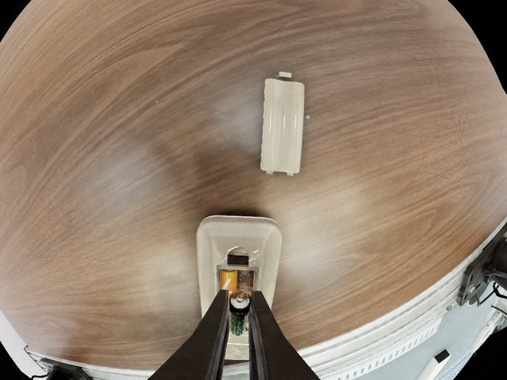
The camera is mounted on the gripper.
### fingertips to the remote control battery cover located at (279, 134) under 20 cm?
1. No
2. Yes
2

